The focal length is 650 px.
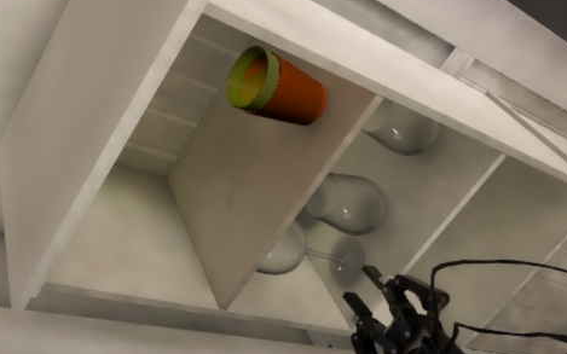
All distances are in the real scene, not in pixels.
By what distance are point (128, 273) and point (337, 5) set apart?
527 millimetres

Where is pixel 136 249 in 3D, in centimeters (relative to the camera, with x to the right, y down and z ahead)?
(-19.4, 9.5, 84.2)

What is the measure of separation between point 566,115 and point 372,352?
2.870ft

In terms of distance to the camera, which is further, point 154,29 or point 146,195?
point 146,195

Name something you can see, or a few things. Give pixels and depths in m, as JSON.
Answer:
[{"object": "orange cup", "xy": [301, 102], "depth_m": 0.751}, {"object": "green cup", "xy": [243, 81], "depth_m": 0.779}, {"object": "clear stemless glass", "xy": [358, 215], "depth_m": 0.949}]

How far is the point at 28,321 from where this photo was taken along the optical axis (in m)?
0.872

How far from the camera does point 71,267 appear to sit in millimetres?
742

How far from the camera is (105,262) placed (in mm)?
785

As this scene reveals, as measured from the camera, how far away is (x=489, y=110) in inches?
41.71

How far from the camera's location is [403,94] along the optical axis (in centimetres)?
73.5

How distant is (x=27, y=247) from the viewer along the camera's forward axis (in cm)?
69.4

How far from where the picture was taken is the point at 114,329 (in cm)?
95.6

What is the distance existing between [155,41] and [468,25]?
2.358ft

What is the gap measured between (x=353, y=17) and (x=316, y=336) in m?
0.612

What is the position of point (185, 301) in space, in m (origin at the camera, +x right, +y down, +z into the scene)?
(-0.124, 0.157, 0.816)

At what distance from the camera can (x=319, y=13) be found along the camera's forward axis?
88.6cm
